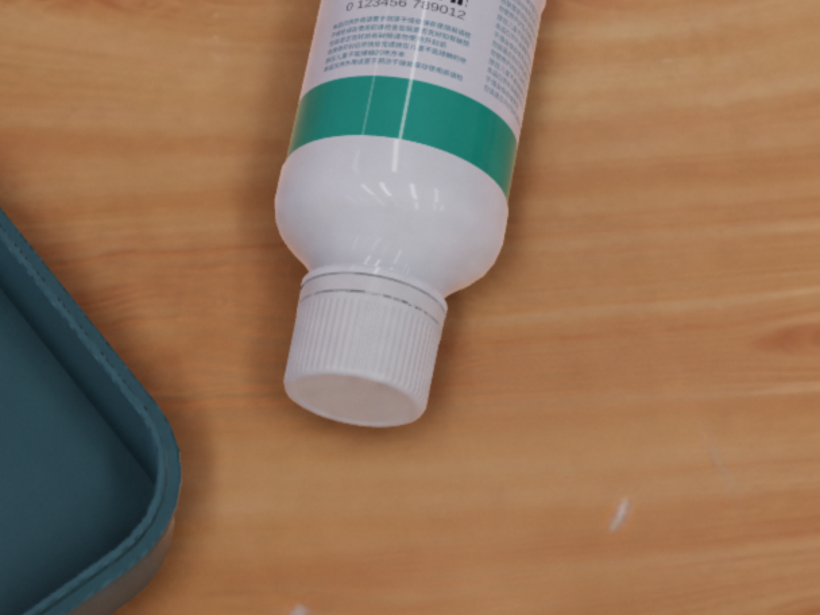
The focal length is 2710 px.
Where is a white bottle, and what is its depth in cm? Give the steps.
Position in the image: (448, 69)
Edges: (302, 85), (521, 124)
Apparent size = √((521 - 302)² + (124 - 85)²) = 222 px
True size ≈ 4.3 cm
Distance = focal length × true size / apparent size = 2710 × 4.3 / 222 = 52.5 cm
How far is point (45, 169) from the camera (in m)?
0.553
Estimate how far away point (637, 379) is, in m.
0.544
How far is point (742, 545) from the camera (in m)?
0.531
